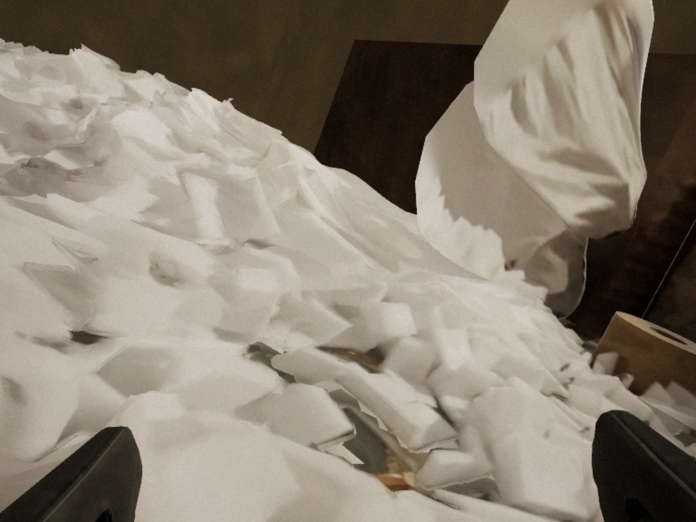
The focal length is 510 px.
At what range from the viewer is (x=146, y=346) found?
0.715 m

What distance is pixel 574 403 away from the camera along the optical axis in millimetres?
1302

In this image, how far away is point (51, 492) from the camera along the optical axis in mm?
79

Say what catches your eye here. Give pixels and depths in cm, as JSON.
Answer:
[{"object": "crumpled white cloth", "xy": [555, 103], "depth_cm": 135.6}]

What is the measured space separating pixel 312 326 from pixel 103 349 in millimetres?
433

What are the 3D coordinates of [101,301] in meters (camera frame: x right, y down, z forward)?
(-0.367, 0.060, 0.758)

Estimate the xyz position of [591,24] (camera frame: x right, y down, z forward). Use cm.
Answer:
(51.8, -50.4, 108.3)

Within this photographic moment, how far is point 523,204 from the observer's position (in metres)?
1.910

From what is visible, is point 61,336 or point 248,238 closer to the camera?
point 61,336

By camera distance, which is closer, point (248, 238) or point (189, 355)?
point (189, 355)

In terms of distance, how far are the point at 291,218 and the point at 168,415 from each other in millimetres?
830

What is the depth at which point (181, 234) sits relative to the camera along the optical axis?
1.062 m

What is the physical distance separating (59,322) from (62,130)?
1.138 meters

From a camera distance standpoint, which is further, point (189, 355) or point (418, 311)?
point (418, 311)

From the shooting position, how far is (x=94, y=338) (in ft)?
2.228

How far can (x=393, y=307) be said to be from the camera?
1192mm

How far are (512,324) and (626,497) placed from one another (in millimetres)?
1357

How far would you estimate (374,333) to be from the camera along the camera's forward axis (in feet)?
3.602
